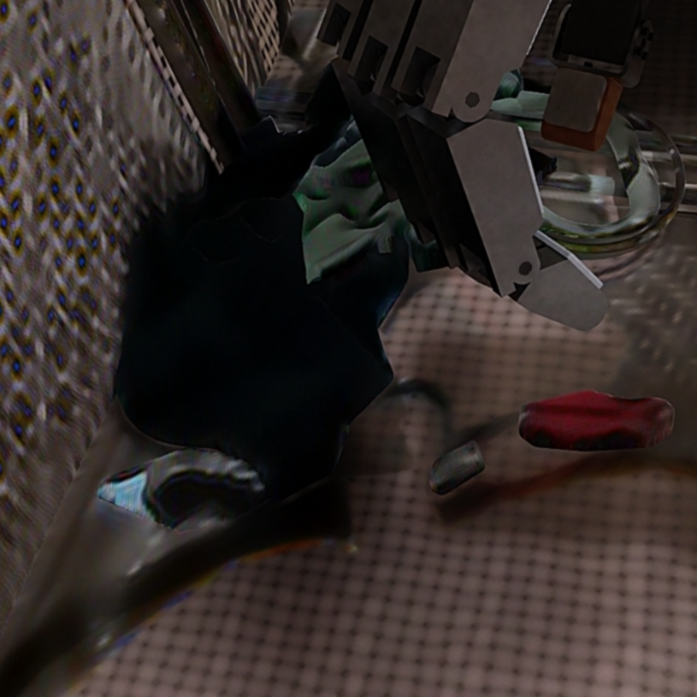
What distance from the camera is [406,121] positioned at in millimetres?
442

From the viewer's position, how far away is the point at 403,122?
17.41 inches

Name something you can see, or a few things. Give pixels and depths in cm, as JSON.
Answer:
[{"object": "long looped fabric scrap", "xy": [638, 182], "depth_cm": 65.0}, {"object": "black cloth", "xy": [279, 352], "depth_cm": 60.4}]

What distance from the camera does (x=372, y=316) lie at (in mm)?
618

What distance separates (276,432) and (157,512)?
6.1 centimetres

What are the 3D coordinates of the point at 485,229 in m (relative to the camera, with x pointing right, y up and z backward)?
(0.044, 0.038, -0.426)

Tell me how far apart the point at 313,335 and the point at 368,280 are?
4.3cm

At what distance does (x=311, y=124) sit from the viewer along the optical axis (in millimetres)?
721

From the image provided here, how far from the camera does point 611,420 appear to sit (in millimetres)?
558

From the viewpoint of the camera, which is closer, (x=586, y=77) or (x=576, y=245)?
(x=586, y=77)

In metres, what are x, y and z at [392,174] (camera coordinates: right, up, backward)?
(0.016, 0.064, -0.484)

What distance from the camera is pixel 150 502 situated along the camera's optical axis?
0.567 m

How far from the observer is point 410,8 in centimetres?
42.7

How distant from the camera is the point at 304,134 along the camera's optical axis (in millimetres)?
714

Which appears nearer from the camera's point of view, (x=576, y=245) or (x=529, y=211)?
(x=529, y=211)

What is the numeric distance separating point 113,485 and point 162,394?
1.92 inches

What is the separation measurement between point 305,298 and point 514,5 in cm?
24.9

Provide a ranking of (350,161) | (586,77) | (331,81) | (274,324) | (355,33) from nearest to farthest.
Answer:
(355,33)
(586,77)
(274,324)
(350,161)
(331,81)
